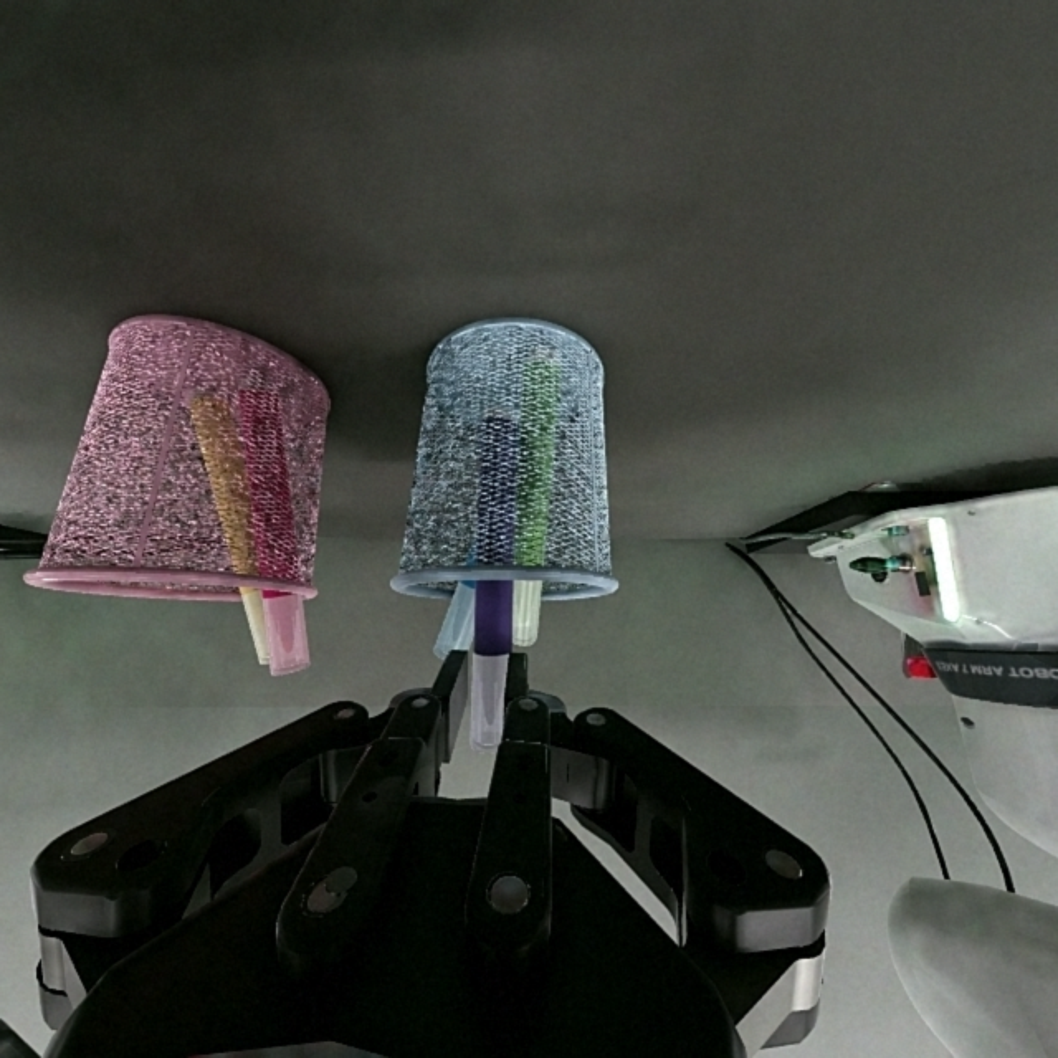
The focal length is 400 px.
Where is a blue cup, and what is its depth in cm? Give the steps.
Position in the image: (577, 351)
Edge pixels: (416, 456), (604, 459)
Size in the image = sqrt((604 - 416)^2 + (459 - 456)^2) = 188 px
Real size: about 7.3 cm
Distance from the camera = focal length * real size / size in the image = 400 * 7.3 / 188 = 15.5 cm
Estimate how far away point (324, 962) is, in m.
0.051
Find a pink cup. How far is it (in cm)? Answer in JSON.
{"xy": [187, 349], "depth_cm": 15.0}
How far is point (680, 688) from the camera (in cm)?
48.5
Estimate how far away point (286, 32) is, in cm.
8.1
